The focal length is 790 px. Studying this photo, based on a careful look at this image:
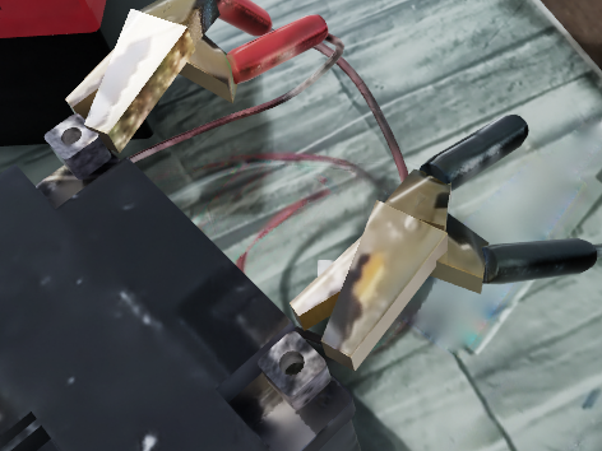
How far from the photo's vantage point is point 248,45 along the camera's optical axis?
241mm

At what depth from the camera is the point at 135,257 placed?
20.3 centimetres

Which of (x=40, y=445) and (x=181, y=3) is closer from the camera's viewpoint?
(x=40, y=445)

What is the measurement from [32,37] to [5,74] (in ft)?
0.083

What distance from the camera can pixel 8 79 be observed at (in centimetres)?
29.9

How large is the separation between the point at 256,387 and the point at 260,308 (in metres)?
0.020

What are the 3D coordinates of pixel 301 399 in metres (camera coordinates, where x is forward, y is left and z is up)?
(0.177, 0.000, -0.039)

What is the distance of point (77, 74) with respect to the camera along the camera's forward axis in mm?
295

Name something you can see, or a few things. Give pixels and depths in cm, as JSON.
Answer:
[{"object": "black battery", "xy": [110, 288], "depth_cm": 20.0}, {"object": "red-handled clamp", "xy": [162, 54], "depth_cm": 21.9}]

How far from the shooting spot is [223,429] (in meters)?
0.177

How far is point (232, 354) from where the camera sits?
0.610 ft

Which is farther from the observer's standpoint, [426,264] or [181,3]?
[181,3]

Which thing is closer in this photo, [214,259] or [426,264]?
[426,264]

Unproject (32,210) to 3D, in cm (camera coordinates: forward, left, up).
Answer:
(21.6, 7.1, 0.4)

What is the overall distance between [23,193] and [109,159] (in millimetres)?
24

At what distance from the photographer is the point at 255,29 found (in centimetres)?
26.7

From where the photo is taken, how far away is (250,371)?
0.190 metres

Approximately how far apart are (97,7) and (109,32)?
0.55 inches
